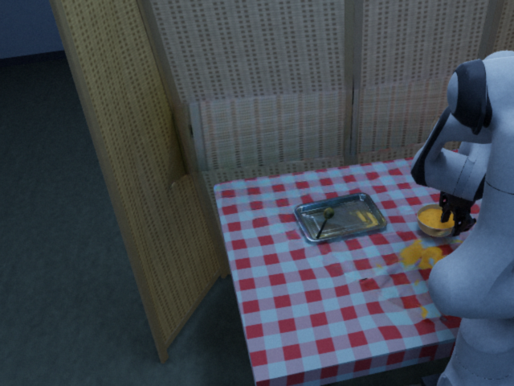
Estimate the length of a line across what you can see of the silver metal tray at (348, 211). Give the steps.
Real size ≈ 25.6 cm
Edge pixels: (299, 224), (378, 208)
Size in pixels = sqrt((378 - 299)^2 + (224 - 208)^2) = 81 px
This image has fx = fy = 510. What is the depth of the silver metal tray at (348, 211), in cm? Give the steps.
Depth = focal length * real size / size in pixels = 510 * 25.6 / 81 = 161.2 cm
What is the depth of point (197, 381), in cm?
197.5
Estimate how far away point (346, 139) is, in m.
1.99
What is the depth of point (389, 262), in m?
1.42
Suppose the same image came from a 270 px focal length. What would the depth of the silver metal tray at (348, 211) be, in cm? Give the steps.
Depth = focal length * real size / size in pixels = 270 * 25.6 / 81 = 85.3 cm
